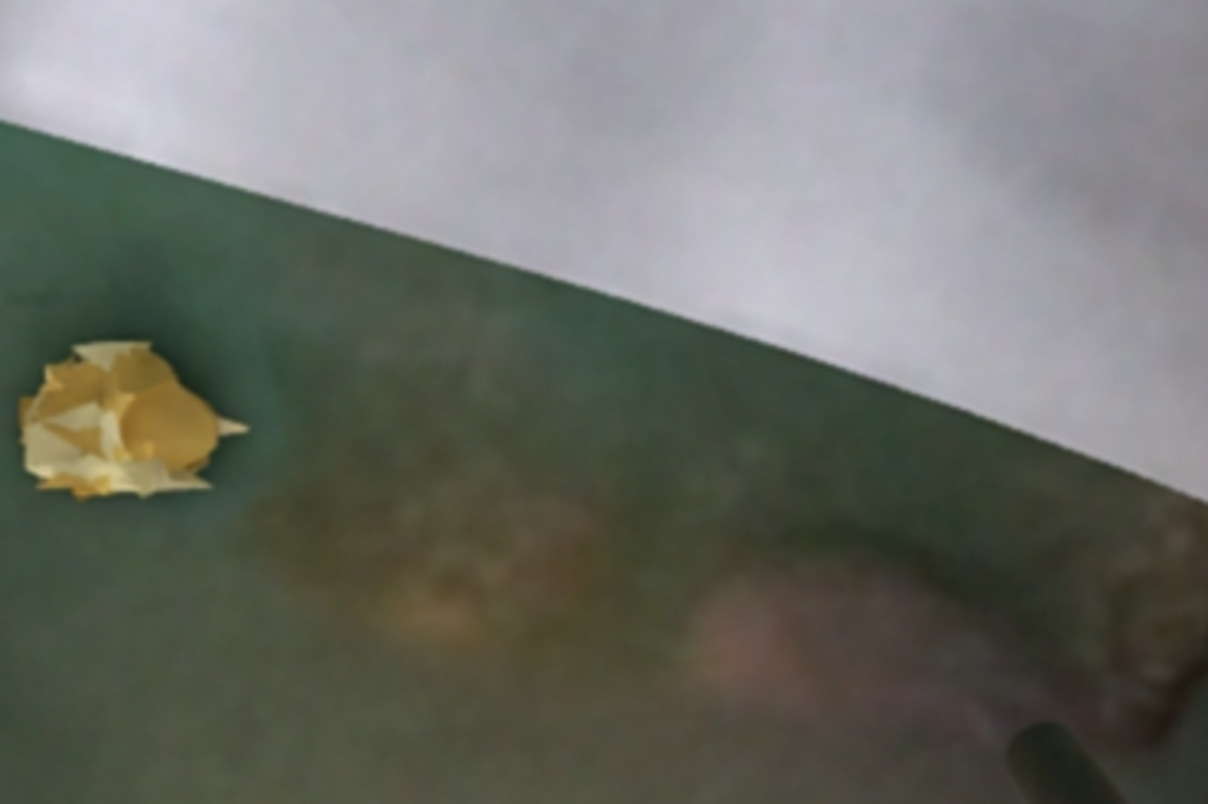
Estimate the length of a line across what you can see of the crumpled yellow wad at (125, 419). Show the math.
Actual span ≈ 5.4 cm
Edges: (20, 425), (217, 414)
Span in pixels = √((217 − 20)² + (425 − 414)²) = 197 px
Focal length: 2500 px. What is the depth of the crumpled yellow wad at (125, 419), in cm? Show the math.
Depth = focal length × actual span / span in pixels = 2500 × 5.4 / 197 = 68.5 cm
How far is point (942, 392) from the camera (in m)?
0.22
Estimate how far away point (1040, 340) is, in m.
0.22
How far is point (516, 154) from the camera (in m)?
0.22
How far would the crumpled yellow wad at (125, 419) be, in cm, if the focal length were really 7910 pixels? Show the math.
Depth = focal length × actual span / span in pixels = 7910 × 5.4 / 197 = 216.8 cm
